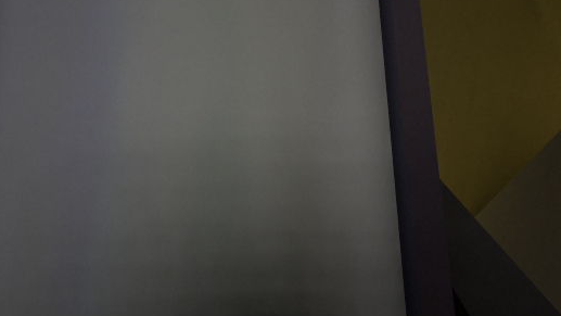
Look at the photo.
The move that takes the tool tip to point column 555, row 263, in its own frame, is 10.3 centimeters right, 6.8 centimeters down and 9.8 centimeters forward.
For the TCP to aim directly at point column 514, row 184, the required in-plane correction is 12.6 centimeters right and 7.9 centimeters down.
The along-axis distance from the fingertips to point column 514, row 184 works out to 17.8 centimeters.
